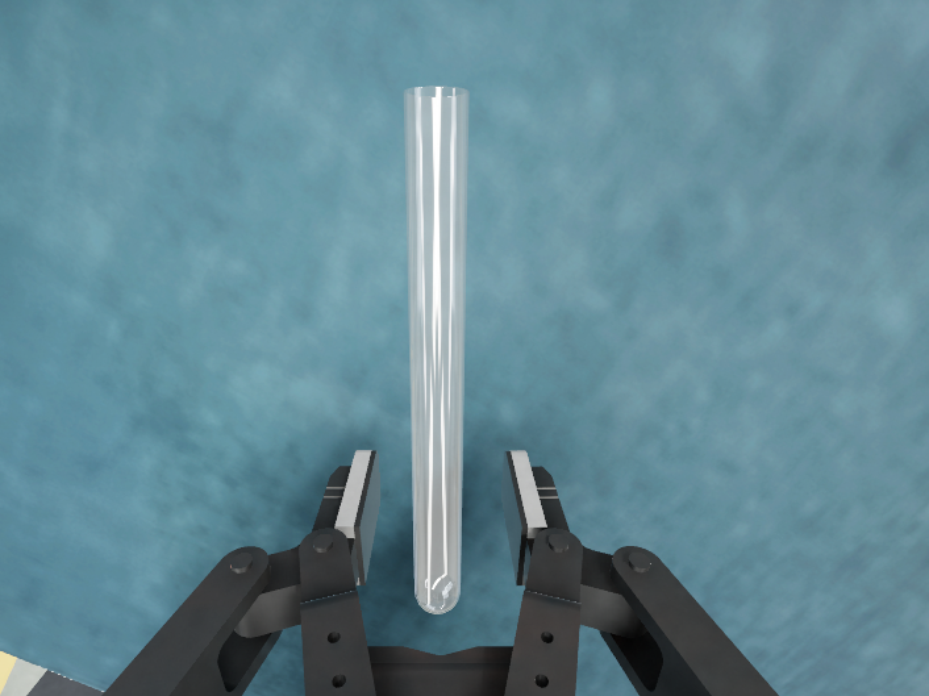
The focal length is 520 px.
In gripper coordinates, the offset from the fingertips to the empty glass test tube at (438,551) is 0.001 meters to the left, 0.047 meters down and 0.015 meters forward.
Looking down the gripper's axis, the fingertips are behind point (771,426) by 0.041 meters.
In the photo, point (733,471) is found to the right of the gripper.
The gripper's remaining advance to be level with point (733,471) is 0.039 meters.
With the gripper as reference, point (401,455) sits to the left.
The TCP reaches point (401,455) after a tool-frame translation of 0.016 meters to the left, 0.018 meters down and 0.039 meters forward.
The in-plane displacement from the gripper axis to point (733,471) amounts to 0.122 meters to the right and 0.026 meters down.
